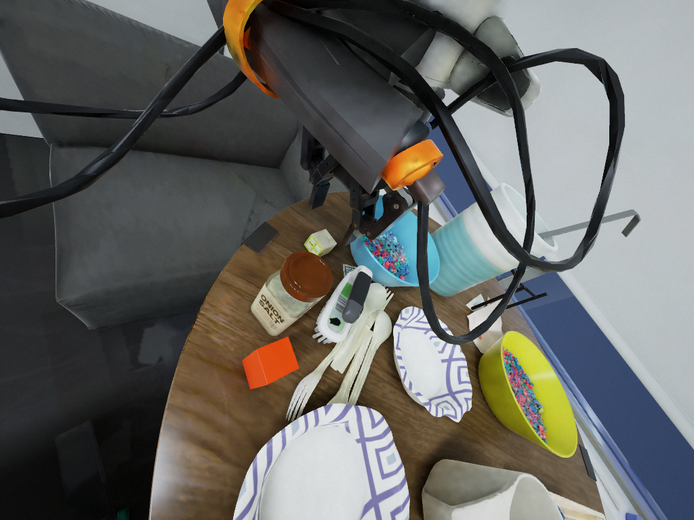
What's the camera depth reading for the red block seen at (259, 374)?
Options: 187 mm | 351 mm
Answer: 187 mm
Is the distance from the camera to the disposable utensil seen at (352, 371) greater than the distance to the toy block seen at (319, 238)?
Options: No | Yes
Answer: No
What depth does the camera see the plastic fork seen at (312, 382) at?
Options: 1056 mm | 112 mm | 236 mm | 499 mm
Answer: 236 mm
